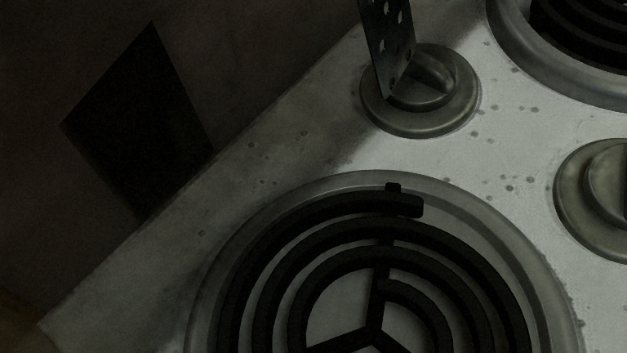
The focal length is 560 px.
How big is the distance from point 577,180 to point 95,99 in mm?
176

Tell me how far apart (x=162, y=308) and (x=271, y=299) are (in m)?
0.049

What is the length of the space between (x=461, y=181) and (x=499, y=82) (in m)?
0.056

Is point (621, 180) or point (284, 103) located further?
point (284, 103)

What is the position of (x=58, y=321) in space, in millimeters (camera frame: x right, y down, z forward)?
(-98, 55, 216)

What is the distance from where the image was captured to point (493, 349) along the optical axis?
0.174m

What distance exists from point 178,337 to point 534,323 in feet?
0.410

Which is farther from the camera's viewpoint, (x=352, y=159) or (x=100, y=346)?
(x=352, y=159)

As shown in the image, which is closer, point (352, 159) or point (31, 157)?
point (31, 157)

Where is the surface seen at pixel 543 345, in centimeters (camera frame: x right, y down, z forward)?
(7.5, 5.5, 18.4)

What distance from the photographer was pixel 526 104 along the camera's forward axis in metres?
0.242

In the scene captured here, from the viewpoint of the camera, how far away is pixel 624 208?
19.8 centimetres

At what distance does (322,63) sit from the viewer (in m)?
0.271

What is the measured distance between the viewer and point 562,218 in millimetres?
209

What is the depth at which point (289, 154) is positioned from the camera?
244mm

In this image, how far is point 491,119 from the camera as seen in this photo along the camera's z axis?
240mm

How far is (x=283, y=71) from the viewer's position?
258 mm
